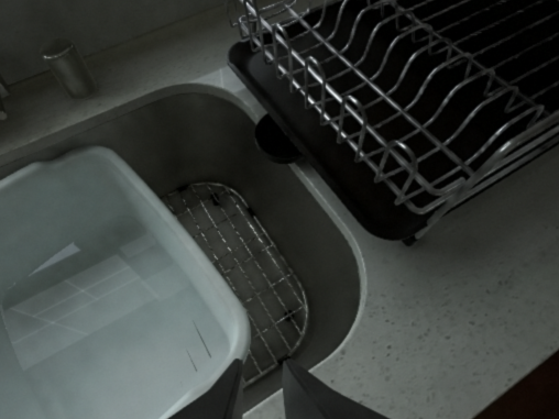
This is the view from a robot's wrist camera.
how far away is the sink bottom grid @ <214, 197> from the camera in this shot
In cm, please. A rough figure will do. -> 64 cm or so.
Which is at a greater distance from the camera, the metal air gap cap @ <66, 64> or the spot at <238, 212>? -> the spot at <238, 212>
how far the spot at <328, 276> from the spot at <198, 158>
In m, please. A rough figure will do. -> Around 0.31 m, point to point.
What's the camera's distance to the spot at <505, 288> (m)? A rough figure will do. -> Looks like 0.36 m.
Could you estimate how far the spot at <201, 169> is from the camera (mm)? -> Estimated at 633 mm.
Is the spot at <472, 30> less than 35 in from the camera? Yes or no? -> yes
